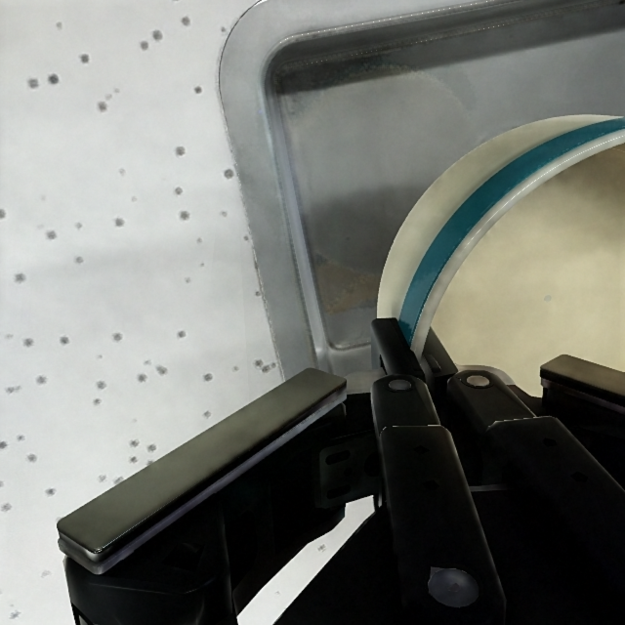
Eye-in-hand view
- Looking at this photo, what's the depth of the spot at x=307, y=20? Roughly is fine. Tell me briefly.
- Maybe 0.20 m.
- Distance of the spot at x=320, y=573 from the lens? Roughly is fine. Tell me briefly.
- About 0.08 m from the camera.
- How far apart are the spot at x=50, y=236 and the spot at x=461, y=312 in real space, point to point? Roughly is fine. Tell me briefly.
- Straight line: 0.15 m.
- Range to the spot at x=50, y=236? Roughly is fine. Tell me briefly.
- About 0.22 m.
